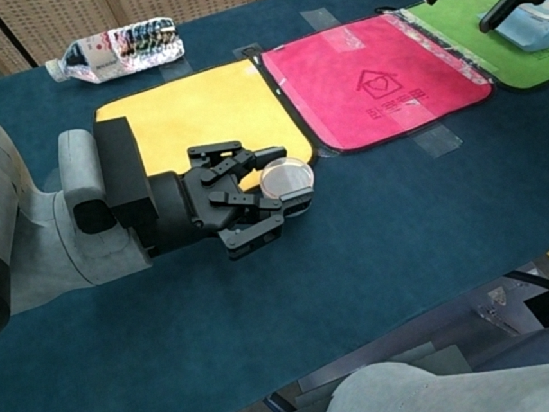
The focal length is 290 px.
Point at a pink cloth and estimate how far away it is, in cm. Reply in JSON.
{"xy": [321, 88], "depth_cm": 46.8}
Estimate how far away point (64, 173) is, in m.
0.184
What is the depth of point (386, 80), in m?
0.465
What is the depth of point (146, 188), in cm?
19.3
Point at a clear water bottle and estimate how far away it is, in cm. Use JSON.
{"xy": [114, 55], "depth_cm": 48.5}
